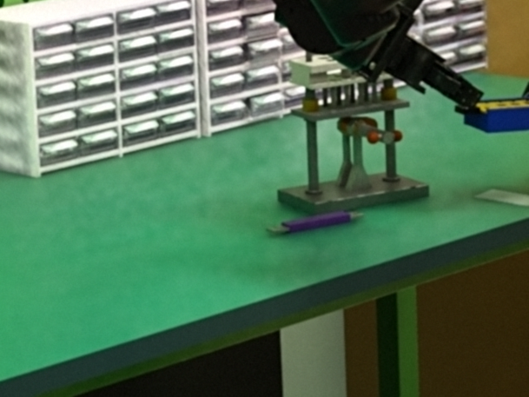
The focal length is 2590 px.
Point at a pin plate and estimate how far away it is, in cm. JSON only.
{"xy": [340, 107], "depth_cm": 341.3}
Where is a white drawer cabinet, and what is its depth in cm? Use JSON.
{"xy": [85, 76], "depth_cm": 372.9}
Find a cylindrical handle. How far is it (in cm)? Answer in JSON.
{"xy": [372, 138], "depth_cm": 333.8}
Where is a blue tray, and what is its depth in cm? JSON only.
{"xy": [518, 117], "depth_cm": 334.7}
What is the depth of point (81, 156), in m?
3.742
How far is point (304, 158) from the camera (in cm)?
371.5
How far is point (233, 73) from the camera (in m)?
3.928
